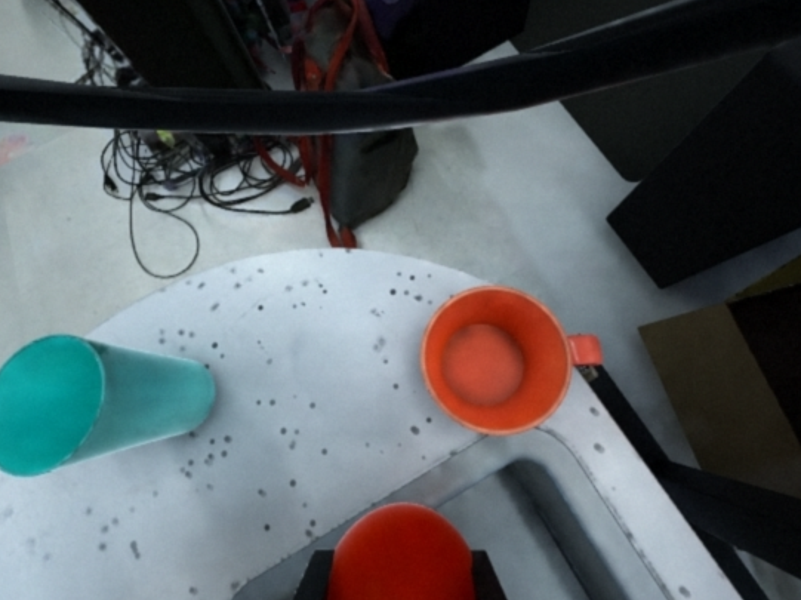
- Looking at the red cup @ (493, 390), how wide is it, in inches?
- 2.3 in.
- Quick one: depth of the teal cup @ (52, 406), in inches?
- 5.4 in.
- How far away from the viewer does the red cup @ (493, 390) sit, in inches?
- 6.4 in.
- Quick check: how far is the red cup @ (493, 390) from the teal cup @ (52, 406), in inches?
- 7.5 in.
